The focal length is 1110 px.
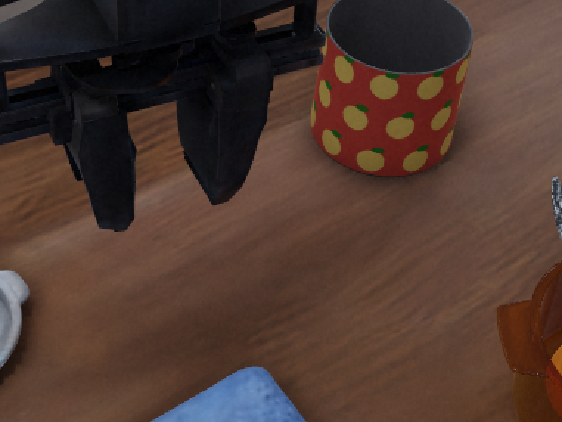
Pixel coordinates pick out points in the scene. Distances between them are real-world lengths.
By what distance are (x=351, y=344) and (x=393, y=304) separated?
0.085 feet

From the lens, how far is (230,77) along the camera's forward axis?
29.9cm

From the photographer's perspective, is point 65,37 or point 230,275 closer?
point 65,37

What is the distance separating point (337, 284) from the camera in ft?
1.394

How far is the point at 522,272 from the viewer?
43.6cm

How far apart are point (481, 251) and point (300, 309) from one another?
80 millimetres

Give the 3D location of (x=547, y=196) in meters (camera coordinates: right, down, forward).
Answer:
(0.111, -0.006, 0.467)

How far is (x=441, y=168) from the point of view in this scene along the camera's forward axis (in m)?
0.475

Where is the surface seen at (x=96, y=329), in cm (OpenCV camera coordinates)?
(-6.7, 4.3, 40.1)

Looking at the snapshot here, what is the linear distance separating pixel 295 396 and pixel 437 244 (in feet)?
0.313

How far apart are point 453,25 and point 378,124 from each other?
0.191 ft

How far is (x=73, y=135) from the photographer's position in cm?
29.3

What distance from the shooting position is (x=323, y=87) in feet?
1.509

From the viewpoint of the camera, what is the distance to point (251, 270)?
42.7 cm

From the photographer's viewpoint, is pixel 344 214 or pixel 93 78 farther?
pixel 344 214

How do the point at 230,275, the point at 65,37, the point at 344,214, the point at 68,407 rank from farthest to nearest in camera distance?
1. the point at 344,214
2. the point at 230,275
3. the point at 68,407
4. the point at 65,37

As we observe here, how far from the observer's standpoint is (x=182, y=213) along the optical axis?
1.462 ft

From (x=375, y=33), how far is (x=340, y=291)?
0.130 meters

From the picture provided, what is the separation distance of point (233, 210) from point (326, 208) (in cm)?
3.8

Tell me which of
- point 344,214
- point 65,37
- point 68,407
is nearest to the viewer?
point 65,37

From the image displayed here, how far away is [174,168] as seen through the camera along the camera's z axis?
1.521ft

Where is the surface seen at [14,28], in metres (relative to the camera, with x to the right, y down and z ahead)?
(-0.068, -0.046, 0.280)

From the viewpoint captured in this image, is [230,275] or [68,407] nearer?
[68,407]
